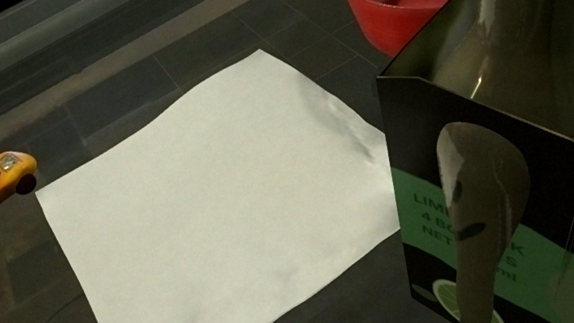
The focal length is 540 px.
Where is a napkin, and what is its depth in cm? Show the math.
Position in the image: (152, 232)
Endpoints: (89, 303), (364, 121)
Apparent size = sqrt((364 - 89)^2 + (303 - 121)^2) = 330 px
Real size ≈ 16.4 cm
Depth = focal length * real size / apparent size = 540 * 16.4 / 330 = 26.8 cm
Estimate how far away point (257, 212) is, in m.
0.264
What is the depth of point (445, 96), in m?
0.129
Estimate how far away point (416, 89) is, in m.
0.135
